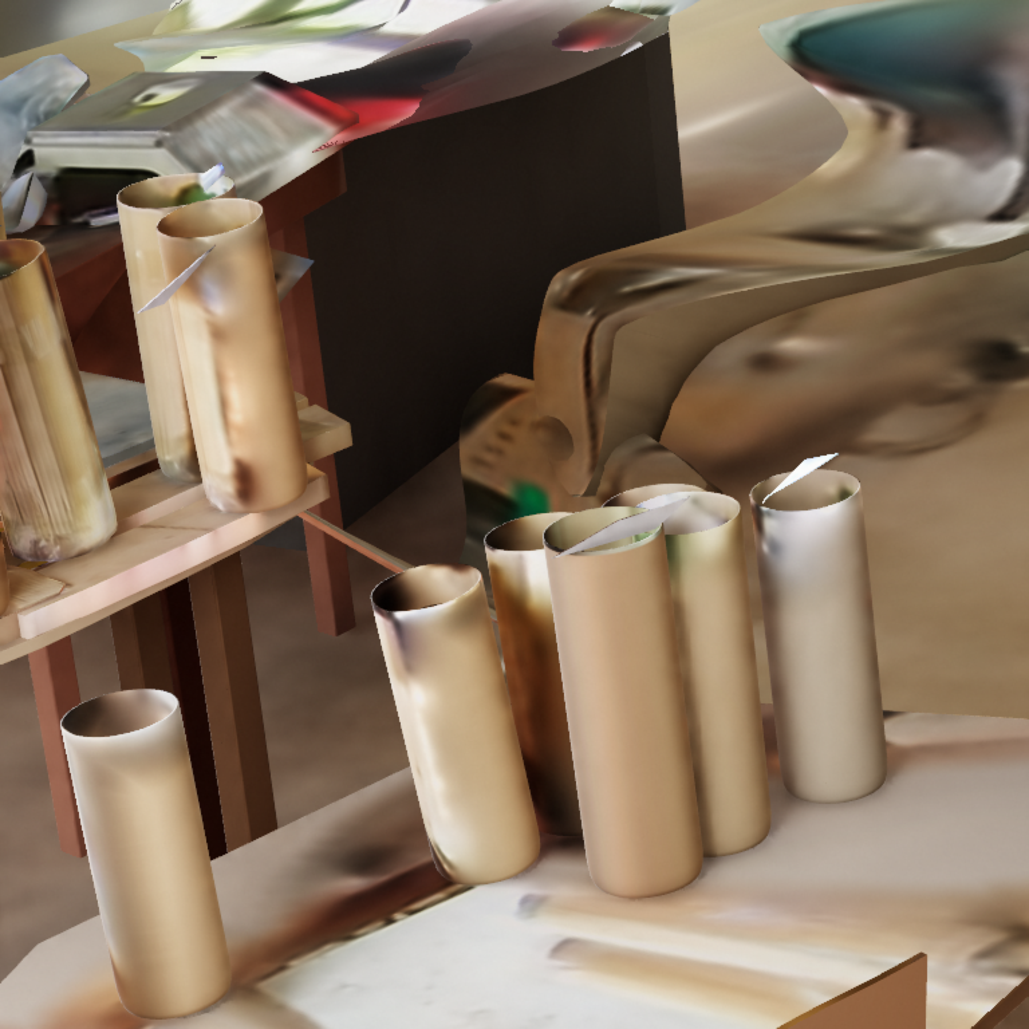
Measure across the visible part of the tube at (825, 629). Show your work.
Actual size ≈ 11.5 cm
Opposite edges: (765, 636), (874, 624)
Size in pixels = √((874 − 765)² + (636 − 624)²) = 110 px
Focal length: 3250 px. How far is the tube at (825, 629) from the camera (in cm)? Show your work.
Distance from the camera = focal length × actual size ÷ size in pixels = 3250 × 11.5 ÷ 110 = 339.8 cm
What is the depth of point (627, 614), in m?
3.174
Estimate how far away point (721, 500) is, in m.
3.316
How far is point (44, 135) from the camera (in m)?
4.477
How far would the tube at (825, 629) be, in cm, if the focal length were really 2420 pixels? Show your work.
Distance from the camera = focal length × actual size ÷ size in pixels = 2420 × 11.5 ÷ 110 = 253.0 cm
